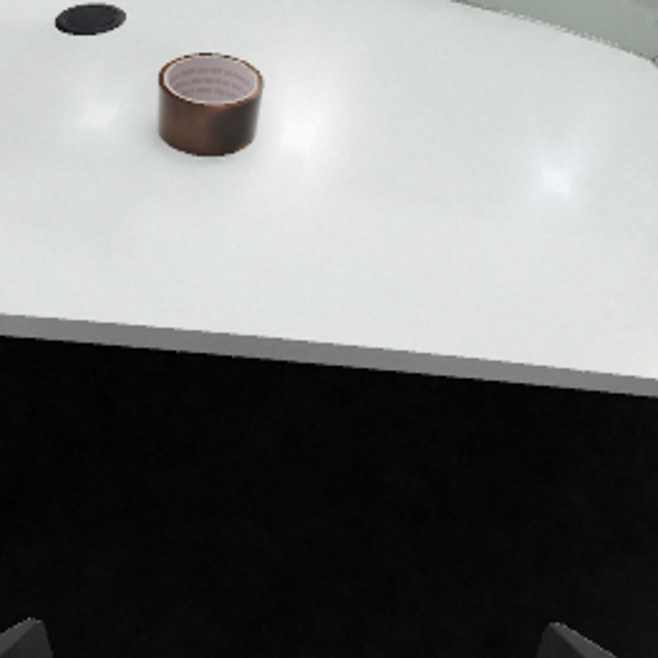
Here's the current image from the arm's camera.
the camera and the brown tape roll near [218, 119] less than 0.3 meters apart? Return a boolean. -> False
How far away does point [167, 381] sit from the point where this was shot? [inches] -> 48.2 inches.
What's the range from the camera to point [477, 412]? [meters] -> That's 1.329 meters.
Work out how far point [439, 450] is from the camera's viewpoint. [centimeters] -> Depth: 125.7 centimeters.
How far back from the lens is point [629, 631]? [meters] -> It's roughly 1.095 meters from the lens.
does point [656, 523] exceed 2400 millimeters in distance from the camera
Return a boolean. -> False
